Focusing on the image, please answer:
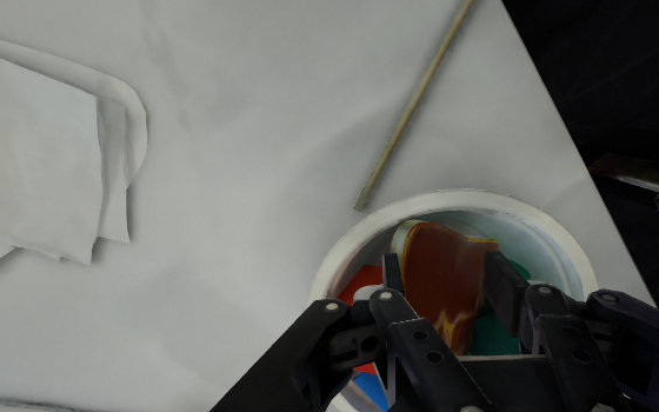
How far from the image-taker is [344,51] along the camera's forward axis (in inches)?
8.02

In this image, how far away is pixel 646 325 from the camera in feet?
0.299

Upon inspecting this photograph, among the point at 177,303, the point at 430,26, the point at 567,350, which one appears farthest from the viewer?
the point at 177,303

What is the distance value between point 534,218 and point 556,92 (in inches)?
35.92

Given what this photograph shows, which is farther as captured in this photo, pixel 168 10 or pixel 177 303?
pixel 177 303

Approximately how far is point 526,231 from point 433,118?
0.276 ft

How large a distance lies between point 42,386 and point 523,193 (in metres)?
0.367

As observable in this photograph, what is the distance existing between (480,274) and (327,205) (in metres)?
0.101

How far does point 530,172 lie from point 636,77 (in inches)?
37.81

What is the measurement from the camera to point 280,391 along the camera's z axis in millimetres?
83

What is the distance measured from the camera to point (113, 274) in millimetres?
257

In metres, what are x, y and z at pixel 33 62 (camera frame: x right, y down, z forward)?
(-0.161, -0.079, 0.224)

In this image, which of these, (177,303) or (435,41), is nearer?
(435,41)

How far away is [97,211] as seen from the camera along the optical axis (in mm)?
239

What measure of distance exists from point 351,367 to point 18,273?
0.256 metres

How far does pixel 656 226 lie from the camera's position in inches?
36.28

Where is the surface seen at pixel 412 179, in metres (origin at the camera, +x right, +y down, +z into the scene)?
(0.053, -0.016, 0.218)

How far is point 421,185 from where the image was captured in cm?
21.9

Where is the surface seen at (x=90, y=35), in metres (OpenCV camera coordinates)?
(-0.128, -0.093, 0.218)

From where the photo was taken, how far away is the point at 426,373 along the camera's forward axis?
77 millimetres

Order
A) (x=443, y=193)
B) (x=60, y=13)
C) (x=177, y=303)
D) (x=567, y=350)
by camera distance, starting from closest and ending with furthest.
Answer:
1. (x=567, y=350)
2. (x=443, y=193)
3. (x=60, y=13)
4. (x=177, y=303)

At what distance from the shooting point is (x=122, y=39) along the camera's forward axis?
0.216 m

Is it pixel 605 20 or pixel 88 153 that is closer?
pixel 88 153
